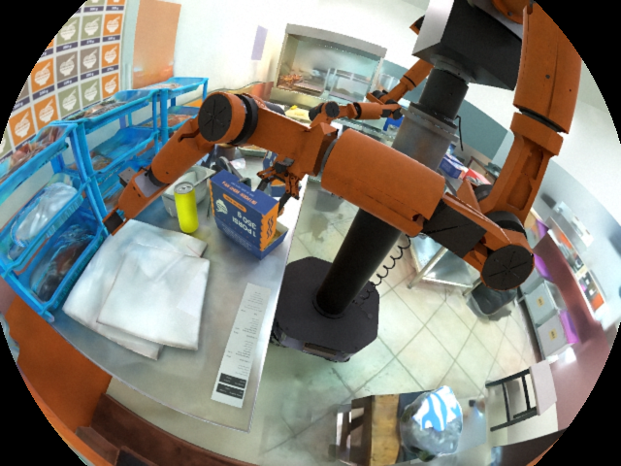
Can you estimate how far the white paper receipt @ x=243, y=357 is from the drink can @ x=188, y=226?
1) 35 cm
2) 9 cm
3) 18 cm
1
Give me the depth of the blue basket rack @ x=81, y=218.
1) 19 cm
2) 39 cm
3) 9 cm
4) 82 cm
2
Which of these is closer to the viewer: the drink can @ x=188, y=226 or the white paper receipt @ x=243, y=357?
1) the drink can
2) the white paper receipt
2
